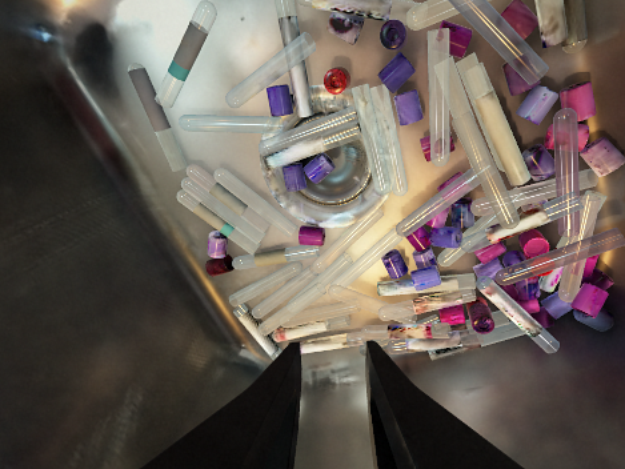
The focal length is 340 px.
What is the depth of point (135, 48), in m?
0.24
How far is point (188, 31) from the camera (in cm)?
22.2
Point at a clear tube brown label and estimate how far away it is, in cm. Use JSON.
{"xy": [171, 153], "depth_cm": 26.0}
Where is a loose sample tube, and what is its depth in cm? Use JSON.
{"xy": [531, 196], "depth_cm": 21.8}
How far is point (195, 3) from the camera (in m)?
0.23
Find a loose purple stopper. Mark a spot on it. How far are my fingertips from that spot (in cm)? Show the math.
Where the fingertips would meet: pixel (333, 357), depth ≈ 11.3 cm
Loose purple stopper: pixel (441, 236), depth ≈ 24.8 cm
Ahead = object depth − fingertip depth = 24.8 − 11.3 = 13.5 cm
Right of the fingertips ≈ 7.5 cm
Down from the fingertips ≈ -4.2 cm
Total distance = √(ahead² + right² + down²) = √(13.5² + 7.5² + (-4.2)²) = 16.0 cm
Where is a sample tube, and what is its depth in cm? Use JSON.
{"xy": [564, 257], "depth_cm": 22.0}
